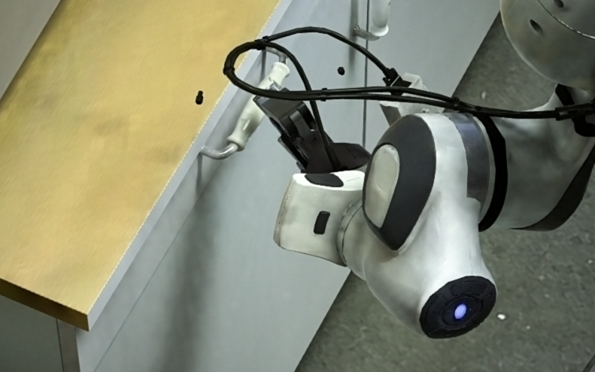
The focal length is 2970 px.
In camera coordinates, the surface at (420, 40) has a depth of 333 cm.
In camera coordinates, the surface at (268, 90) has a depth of 239 cm.
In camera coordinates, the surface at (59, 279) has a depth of 251 cm.
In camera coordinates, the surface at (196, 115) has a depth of 260 cm.
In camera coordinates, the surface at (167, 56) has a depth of 264 cm.
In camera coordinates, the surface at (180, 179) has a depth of 259 cm.
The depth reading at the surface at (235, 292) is 300 cm.
